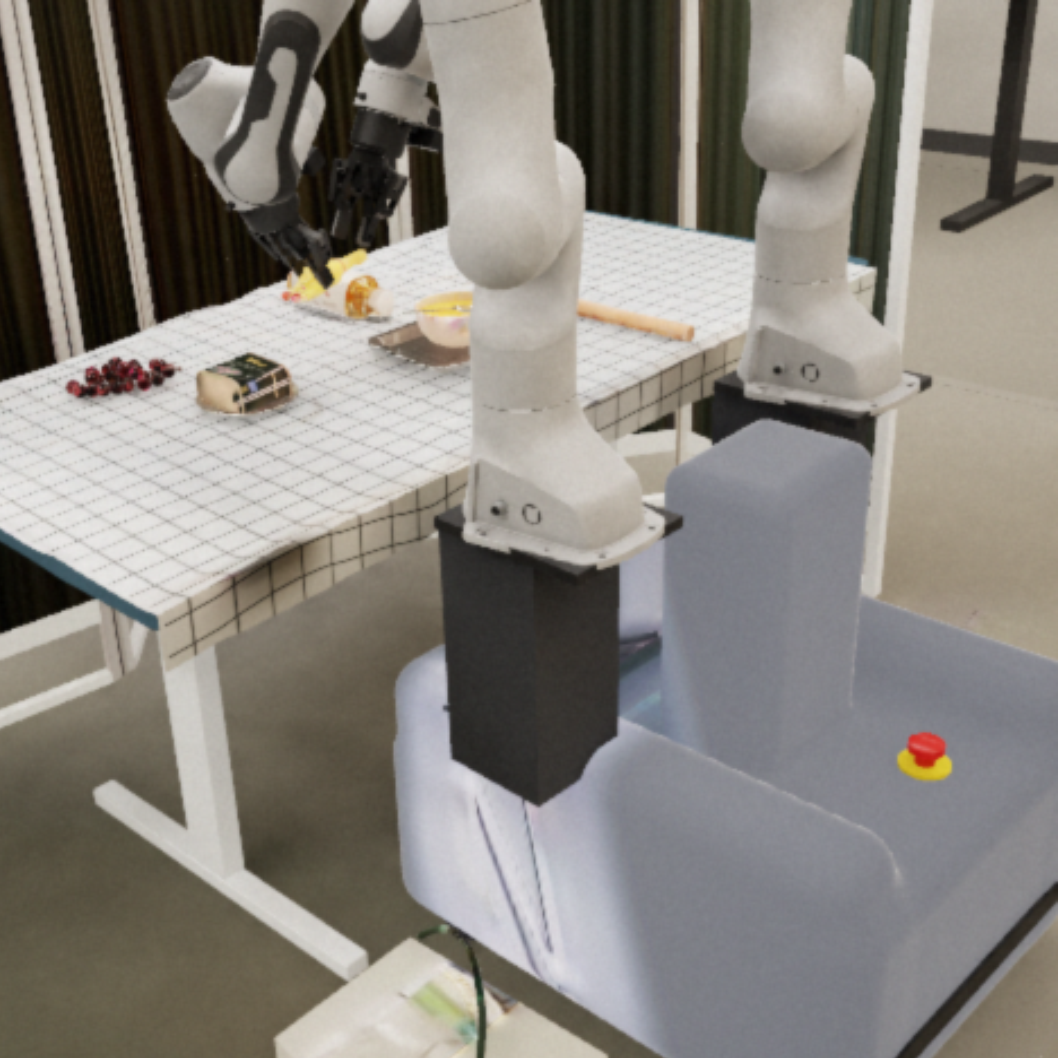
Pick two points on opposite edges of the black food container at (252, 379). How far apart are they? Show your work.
Physical size ~ 12.2 cm
Endpoints: (201, 400), (286, 367)
Size in the image = sqrt((286 - 201)**2 + (400 - 367)**2) = 91 px
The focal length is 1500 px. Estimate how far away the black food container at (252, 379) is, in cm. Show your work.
Depth = focal length * physical size / size in the image = 1500 * 12.2 / 91 = 201.1 cm
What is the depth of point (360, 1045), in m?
1.817
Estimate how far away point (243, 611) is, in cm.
160.1
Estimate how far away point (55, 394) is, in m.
2.091
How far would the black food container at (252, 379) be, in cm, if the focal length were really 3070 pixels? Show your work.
Depth = focal length * physical size / size in the image = 3070 * 12.2 / 91 = 411.6 cm
